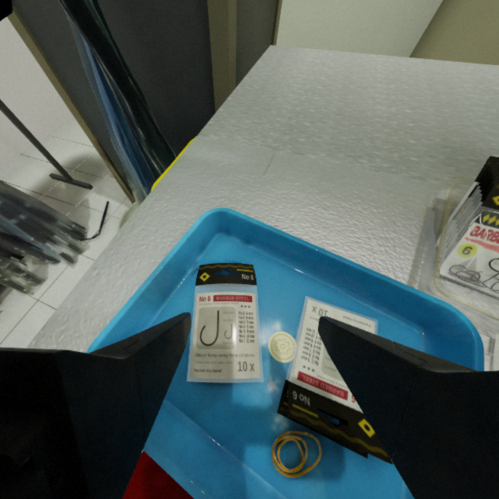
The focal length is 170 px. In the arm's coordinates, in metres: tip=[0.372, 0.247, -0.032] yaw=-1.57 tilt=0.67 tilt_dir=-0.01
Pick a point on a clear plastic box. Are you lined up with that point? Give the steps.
Clear plastic box: at (464, 183)
Going straight down, the gripper lands at: (246, 334)
Error right in the picture: about 0.282 m
Error up in the picture: about 0.194 m
Picture right, in the arm's axes = (cos(yaw), sin(yaw)) = (cos(-1.57), sin(-1.57)) = (0.001, -1.000)
Picture up, in the arm's axes = (-sin(yaw), cos(yaw)) = (1.000, 0.001)
Move = error right * picture right + error up * picture up = 0.282 * (0.001, -1.000) + 0.194 * (1.000, 0.001) = (0.194, -0.282) m
Target = tip + move = (0.372, 0.247) + (0.194, -0.282) = (0.566, -0.035) m
Length of the move = sqrt(0.194^2 + (-0.282)^2) = 0.342 m
Lined up (within 0.02 m)? 0.342 >= 0.02, so no
